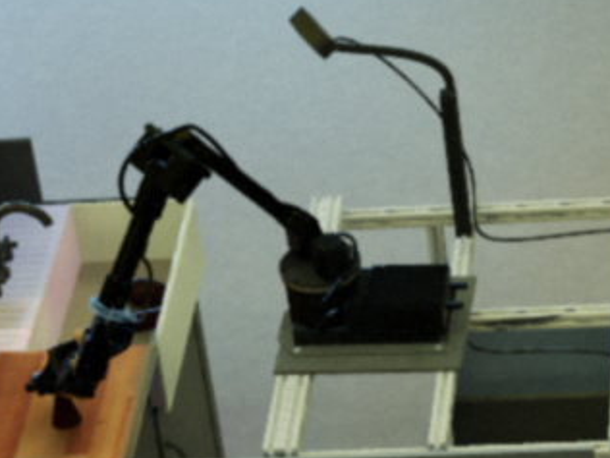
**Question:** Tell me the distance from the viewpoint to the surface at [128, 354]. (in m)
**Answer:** Approx. 4.49 m.

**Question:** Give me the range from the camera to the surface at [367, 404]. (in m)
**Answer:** Approx. 5.26 m.

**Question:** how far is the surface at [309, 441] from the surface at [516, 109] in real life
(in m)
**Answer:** Approx. 0.93 m.

